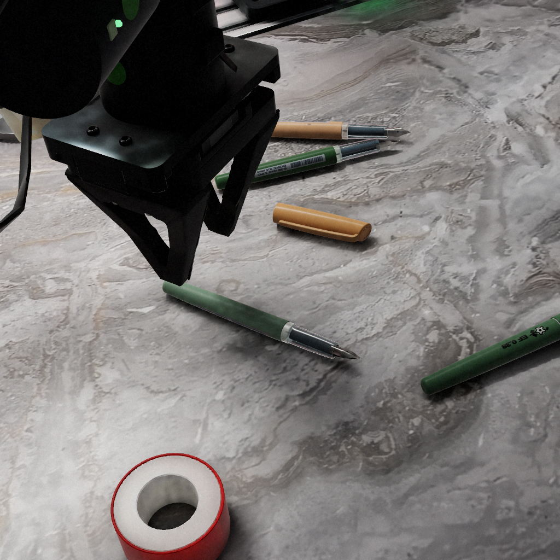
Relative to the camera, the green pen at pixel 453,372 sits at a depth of forty-five centimetres.
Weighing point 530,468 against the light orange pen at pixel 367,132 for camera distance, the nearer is point 530,468.
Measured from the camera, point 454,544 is forty centimetres away.
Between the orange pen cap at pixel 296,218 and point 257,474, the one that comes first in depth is point 257,474.
